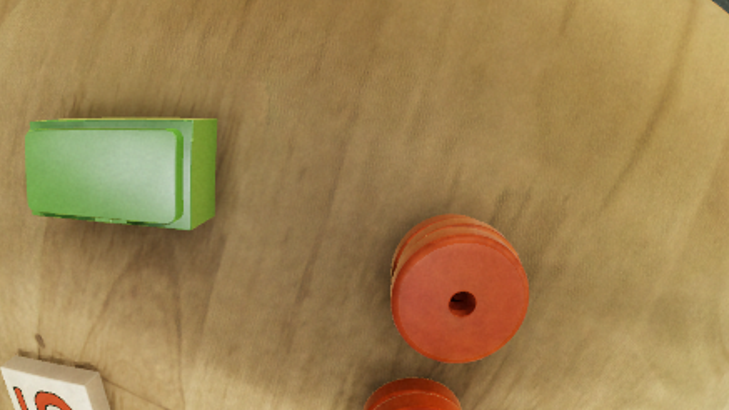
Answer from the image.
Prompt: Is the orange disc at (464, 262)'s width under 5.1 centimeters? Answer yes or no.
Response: yes

